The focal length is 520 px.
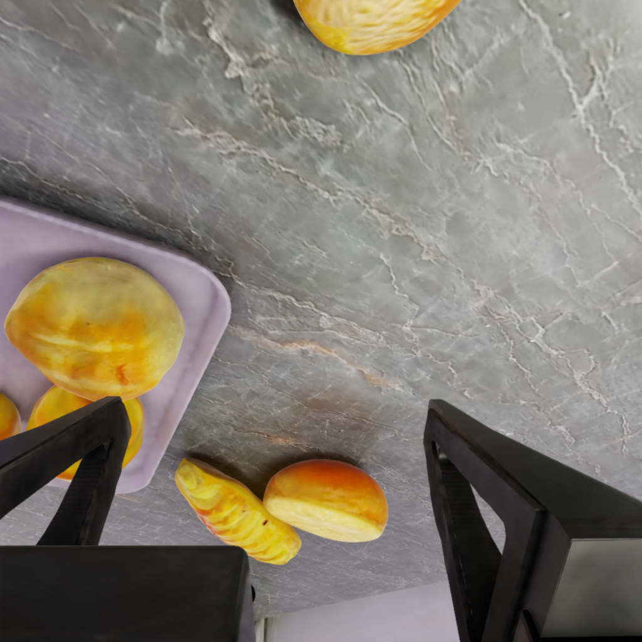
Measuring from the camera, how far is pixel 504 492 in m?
0.093

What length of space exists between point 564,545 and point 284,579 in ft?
2.130

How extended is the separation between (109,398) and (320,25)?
0.127m

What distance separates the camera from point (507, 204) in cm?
24.2

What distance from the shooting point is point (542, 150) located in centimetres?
22.2

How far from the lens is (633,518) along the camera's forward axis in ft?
0.254

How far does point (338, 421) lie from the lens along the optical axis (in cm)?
37.8

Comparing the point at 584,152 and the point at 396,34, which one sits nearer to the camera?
the point at 396,34

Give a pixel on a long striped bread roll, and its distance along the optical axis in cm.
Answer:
[231,513], 37.7 cm

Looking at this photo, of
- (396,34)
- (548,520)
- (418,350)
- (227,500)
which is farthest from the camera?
(227,500)

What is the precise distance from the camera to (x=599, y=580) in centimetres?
7.8

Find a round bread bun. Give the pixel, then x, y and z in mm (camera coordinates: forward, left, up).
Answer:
(81, 309), at (230, 106, 5)

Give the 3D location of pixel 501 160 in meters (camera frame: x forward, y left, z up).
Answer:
(0.225, -0.078, 0.070)

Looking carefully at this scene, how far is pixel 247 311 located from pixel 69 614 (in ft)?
0.756

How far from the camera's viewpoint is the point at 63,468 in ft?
0.386

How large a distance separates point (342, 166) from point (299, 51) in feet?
0.165

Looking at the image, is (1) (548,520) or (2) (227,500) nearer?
(1) (548,520)

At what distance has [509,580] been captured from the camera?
0.092 m

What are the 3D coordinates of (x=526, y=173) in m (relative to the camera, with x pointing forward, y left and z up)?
(0.230, -0.091, 0.065)
